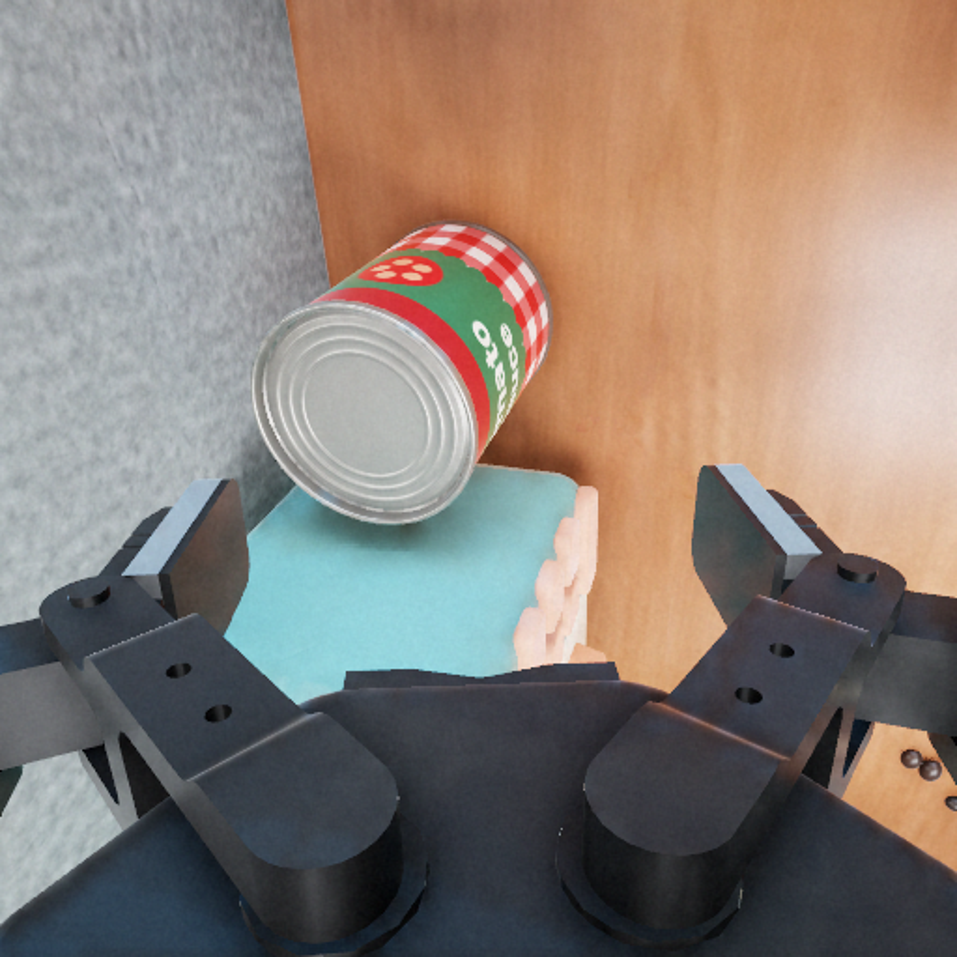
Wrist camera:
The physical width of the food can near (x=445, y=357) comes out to 6.2 cm.
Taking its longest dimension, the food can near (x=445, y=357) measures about 10.3 cm.
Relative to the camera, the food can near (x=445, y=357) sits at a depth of 19.6 cm.
